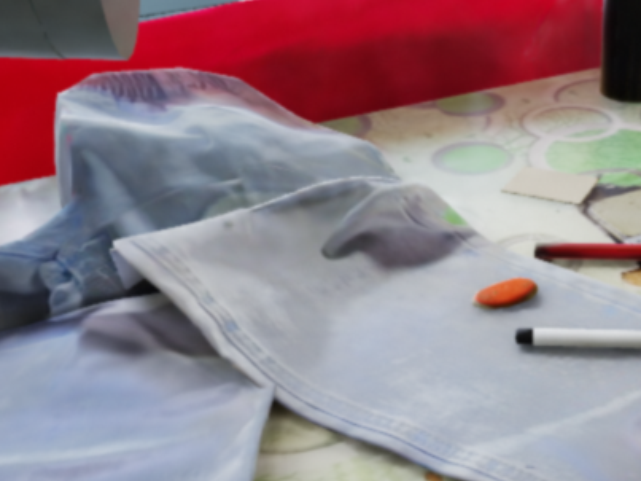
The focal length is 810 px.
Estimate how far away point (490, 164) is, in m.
0.68
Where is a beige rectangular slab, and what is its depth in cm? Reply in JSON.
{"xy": [551, 188], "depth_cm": 62.6}
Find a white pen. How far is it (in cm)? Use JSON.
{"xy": [522, 338], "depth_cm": 45.8}
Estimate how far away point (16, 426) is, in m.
0.43
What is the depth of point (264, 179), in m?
0.59
